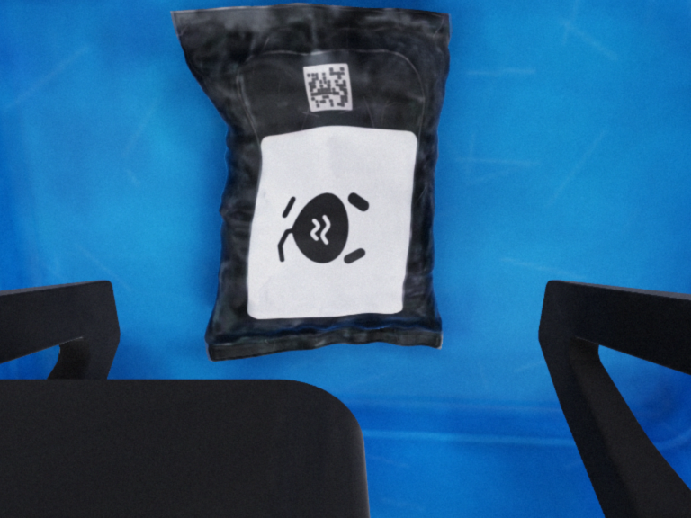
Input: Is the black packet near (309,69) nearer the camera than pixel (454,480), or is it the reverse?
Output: black packet near (309,69)
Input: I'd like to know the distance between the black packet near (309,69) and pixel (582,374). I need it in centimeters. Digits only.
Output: 11.0
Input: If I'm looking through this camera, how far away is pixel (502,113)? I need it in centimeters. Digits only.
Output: 19.4
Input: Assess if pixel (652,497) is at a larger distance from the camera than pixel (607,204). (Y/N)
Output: N.
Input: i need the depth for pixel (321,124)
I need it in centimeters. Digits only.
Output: 16.6
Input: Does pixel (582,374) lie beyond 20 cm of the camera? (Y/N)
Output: N.
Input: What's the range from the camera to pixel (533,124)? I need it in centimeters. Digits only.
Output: 19.6
